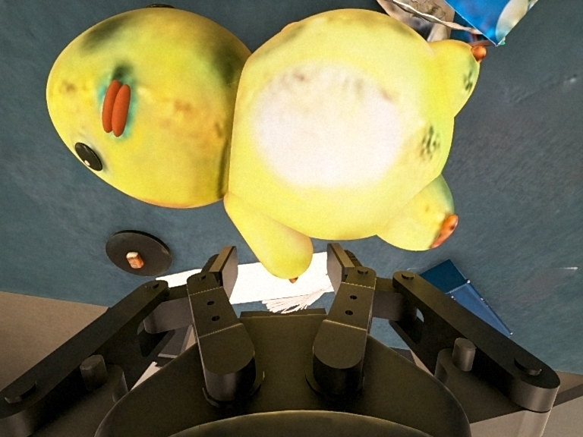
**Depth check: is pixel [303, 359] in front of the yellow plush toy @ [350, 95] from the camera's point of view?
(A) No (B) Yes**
B

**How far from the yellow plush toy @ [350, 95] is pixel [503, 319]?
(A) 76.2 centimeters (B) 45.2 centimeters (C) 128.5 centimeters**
B

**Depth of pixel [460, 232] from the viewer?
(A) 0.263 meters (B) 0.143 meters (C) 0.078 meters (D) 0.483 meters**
A

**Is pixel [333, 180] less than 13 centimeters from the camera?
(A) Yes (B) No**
A

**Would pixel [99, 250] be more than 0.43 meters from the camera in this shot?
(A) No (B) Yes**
A

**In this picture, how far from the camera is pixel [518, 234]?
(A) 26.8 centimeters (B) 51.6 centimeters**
A

